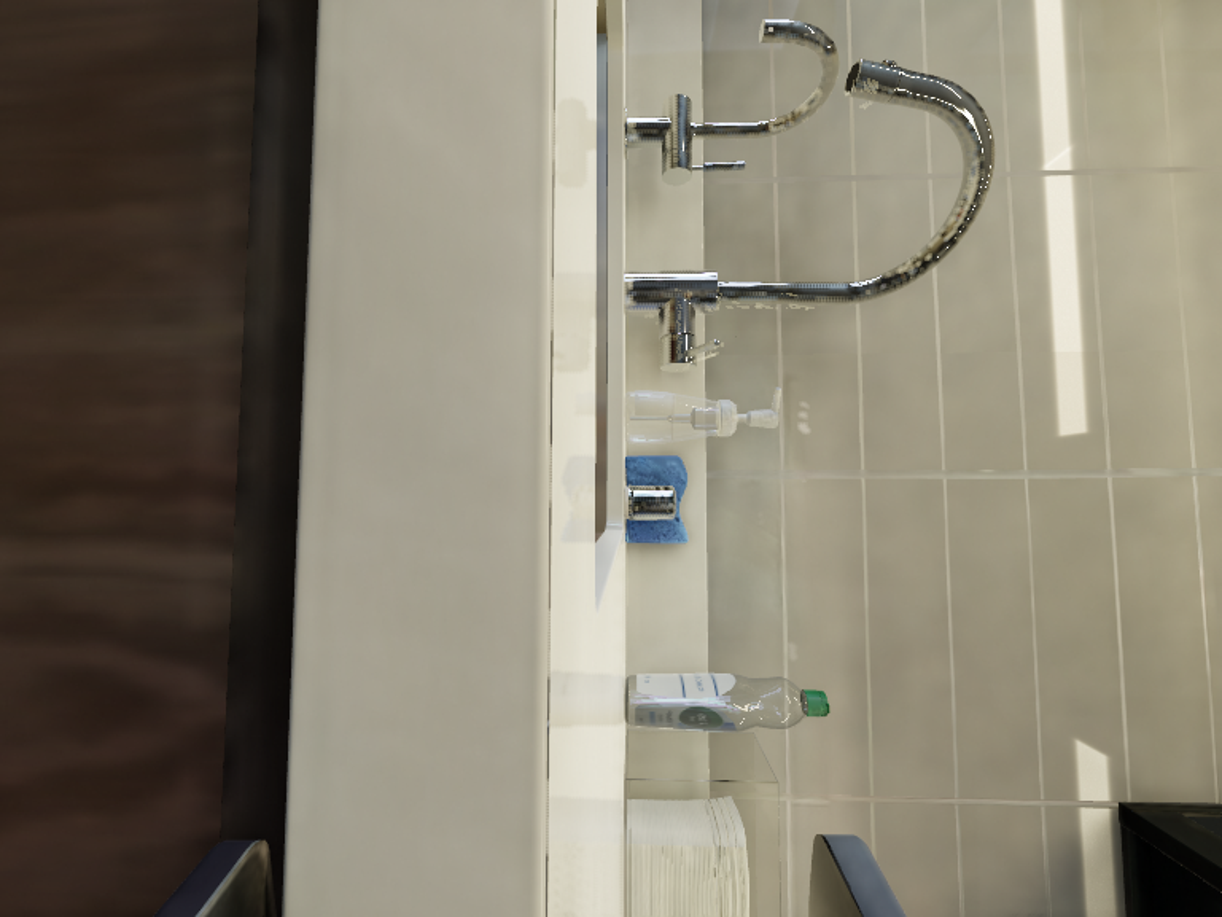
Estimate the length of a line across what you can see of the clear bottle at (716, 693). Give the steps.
Real size ≈ 6.1 cm
Edges: (716, 673), (716, 731)
Size in the image = 731 - 673 = 58 px
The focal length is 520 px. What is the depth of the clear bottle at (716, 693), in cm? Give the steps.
Depth = focal length * real size / size in the image = 520 * 6.1 / 58 = 54.7 cm
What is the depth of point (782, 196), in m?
0.703
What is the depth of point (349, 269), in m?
0.083
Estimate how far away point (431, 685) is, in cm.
7.8
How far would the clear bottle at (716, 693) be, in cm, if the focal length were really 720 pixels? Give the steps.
Depth = focal length * real size / size in the image = 720 * 6.1 / 58 = 75.7 cm
